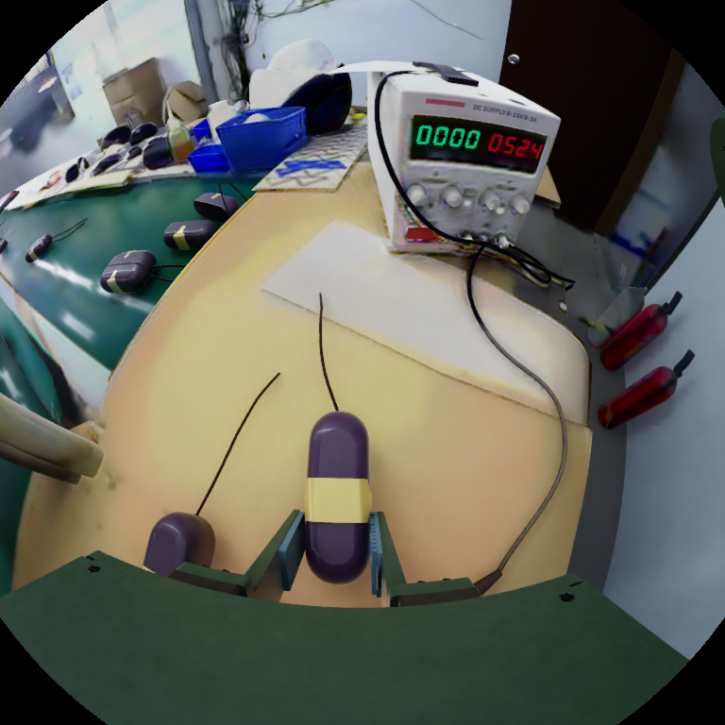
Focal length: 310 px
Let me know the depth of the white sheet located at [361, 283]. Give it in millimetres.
270 mm
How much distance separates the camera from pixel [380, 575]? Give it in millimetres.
104 mm
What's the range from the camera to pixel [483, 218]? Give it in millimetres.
252 mm
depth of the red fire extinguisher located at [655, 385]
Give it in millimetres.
705 mm
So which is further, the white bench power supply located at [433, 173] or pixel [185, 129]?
pixel [185, 129]
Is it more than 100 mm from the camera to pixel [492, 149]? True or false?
true
